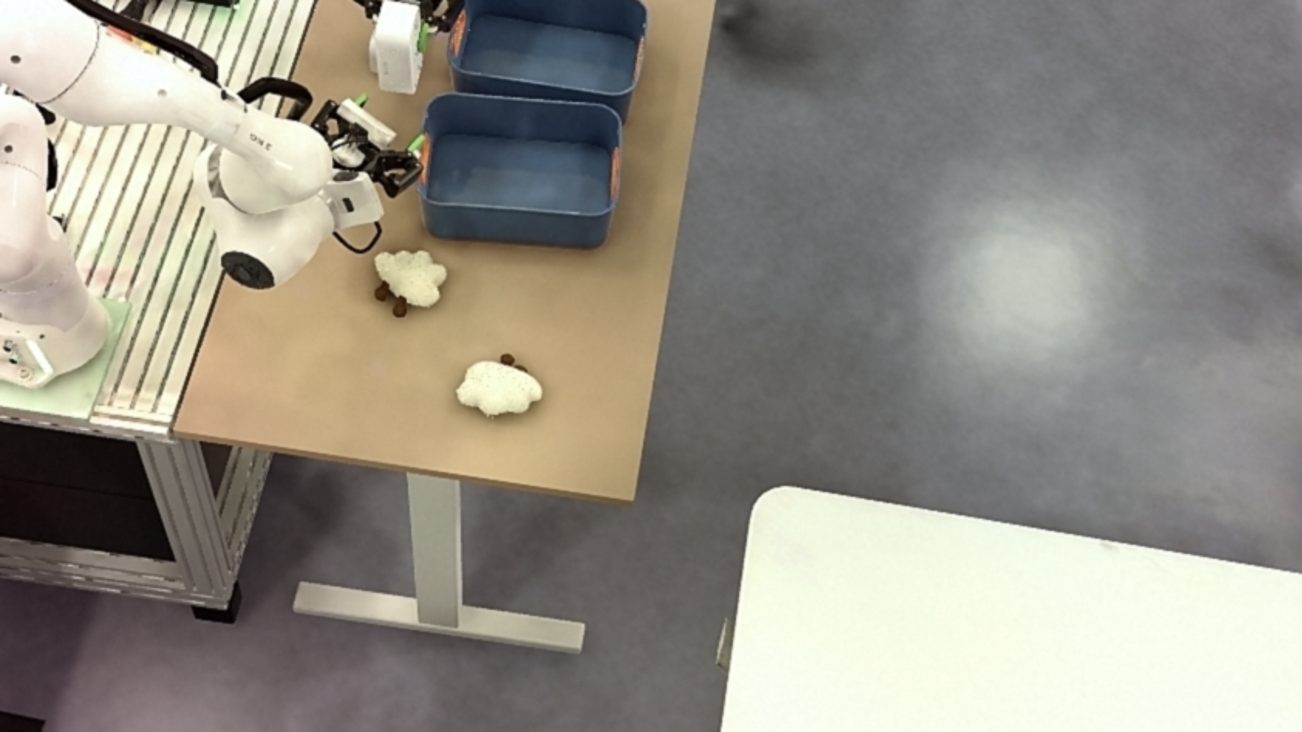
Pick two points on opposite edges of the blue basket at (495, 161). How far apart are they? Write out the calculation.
Physical span ≈ 21.4 cm
Edge pixels: (512, 244), (523, 99)
Span in pixels = sqrt((523 - 512)^2 + (244 - 99)^2) = 145 px
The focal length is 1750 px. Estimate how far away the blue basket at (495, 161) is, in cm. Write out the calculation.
Distance = focal length * physical span / span in pixels = 1750 * 21.4 / 145 = 258.3 cm
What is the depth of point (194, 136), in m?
2.68
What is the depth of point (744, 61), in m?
3.90
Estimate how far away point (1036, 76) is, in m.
4.00
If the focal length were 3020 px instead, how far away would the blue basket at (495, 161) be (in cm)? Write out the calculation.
Distance = focal length * physical span / span in pixels = 3020 * 21.4 / 145 = 445.7 cm
